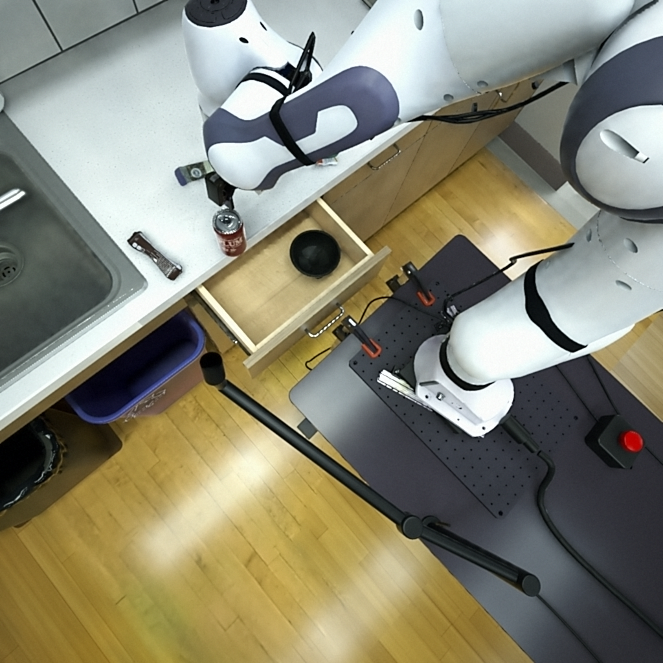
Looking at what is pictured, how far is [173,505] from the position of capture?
1493 mm

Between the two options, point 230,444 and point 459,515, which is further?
point 230,444

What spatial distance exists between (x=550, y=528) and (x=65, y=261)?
3.994ft

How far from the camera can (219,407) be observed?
160.1 cm

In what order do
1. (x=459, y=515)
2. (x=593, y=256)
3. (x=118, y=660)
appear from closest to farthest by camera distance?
1. (x=593, y=256)
2. (x=459, y=515)
3. (x=118, y=660)

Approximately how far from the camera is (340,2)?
108.3cm

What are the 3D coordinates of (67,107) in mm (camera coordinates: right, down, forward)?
(-585, -495, 907)

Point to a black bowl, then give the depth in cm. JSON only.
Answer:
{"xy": [315, 256], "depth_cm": 103.9}

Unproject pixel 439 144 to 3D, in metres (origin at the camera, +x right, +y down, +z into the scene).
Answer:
(0.377, -0.653, 1.434)

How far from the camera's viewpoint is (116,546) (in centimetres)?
143.9

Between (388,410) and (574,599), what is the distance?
0.531 metres

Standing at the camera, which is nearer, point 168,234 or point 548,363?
point 548,363

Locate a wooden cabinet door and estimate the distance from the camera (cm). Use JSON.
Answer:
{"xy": [418, 178], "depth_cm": 158.9}

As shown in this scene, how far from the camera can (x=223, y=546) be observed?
4.851ft

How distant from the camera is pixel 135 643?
137.3 centimetres

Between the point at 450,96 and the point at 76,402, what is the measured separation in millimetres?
1144

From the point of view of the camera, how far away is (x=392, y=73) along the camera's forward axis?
0.328 meters

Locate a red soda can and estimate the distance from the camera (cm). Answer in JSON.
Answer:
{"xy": [229, 219], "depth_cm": 77.2}

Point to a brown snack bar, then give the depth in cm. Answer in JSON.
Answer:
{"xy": [170, 270], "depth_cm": 81.7}

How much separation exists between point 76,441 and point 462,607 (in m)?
1.464

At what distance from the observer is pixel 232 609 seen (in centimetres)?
143.2
